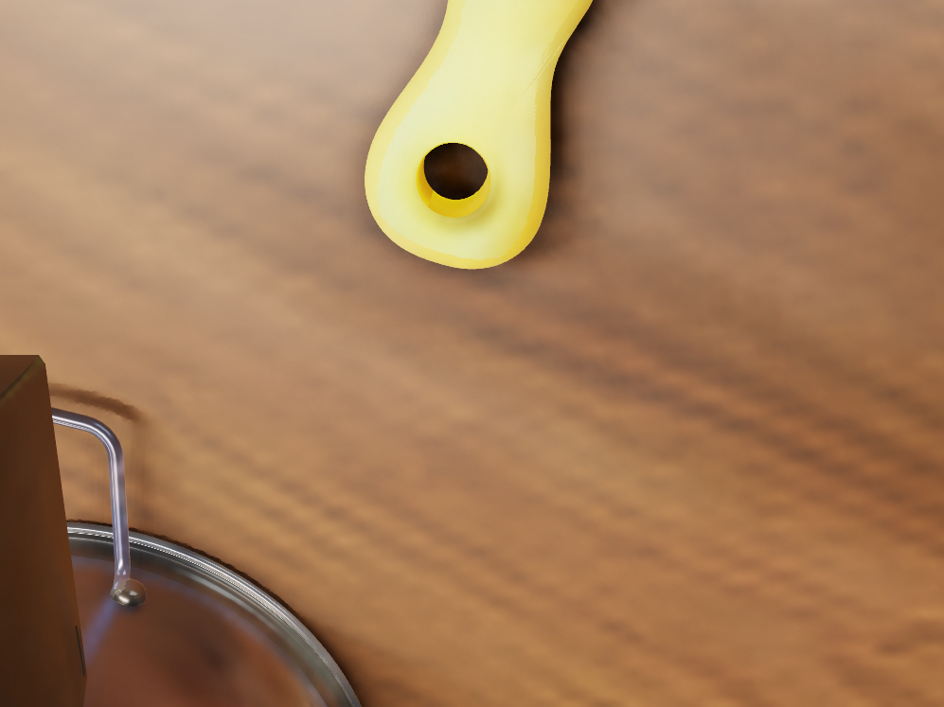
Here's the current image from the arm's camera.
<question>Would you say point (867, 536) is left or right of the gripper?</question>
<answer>Right.</answer>
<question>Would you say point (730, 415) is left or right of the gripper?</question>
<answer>Right.</answer>
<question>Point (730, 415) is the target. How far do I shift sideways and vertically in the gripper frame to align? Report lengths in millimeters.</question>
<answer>Right 34 mm, down 39 mm.</answer>
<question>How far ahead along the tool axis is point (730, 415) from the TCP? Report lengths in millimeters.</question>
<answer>97 mm.</answer>
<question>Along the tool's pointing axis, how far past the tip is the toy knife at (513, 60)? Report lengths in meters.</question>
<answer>0.084 m.</answer>
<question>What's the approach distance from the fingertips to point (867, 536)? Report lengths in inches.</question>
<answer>3.7 in.</answer>
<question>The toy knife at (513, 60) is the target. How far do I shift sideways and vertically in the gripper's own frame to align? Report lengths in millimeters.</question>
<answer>Right 1 mm, up 12 mm.</answer>
